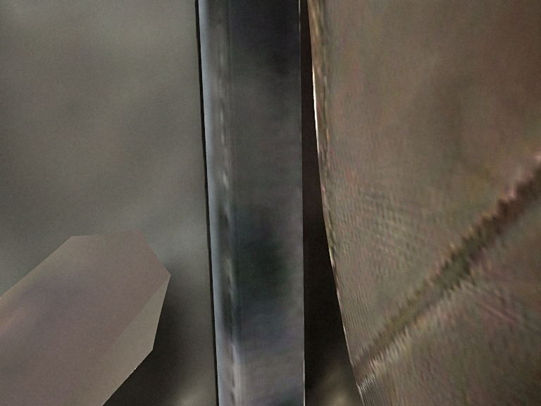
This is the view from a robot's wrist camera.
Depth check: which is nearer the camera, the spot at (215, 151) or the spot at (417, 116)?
The spot at (417, 116), by the look of it.
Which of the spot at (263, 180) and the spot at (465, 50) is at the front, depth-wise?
That's the spot at (465, 50).
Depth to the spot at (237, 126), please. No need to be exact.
Depth: 11cm.
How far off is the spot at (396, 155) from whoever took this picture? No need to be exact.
It's 10cm away.
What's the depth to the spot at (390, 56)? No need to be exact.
Estimated at 10cm.
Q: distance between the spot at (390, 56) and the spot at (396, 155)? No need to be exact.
It comes to 2cm.
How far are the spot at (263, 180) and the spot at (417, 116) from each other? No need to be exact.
Approximately 4cm.
